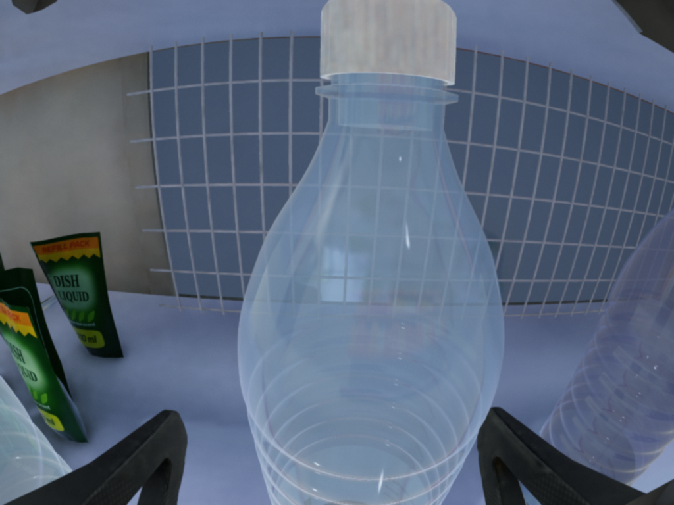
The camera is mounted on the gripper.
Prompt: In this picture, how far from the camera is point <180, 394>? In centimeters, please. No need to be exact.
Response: 31 centimetres.

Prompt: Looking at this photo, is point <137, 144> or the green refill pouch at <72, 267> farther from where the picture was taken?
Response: Point <137, 144>.

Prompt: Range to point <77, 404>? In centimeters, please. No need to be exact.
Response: 27 centimetres.

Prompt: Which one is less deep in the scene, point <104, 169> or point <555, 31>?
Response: Point <555, 31>.

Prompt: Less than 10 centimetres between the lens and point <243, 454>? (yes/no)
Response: No.

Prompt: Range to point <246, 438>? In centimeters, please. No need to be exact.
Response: 27 centimetres.

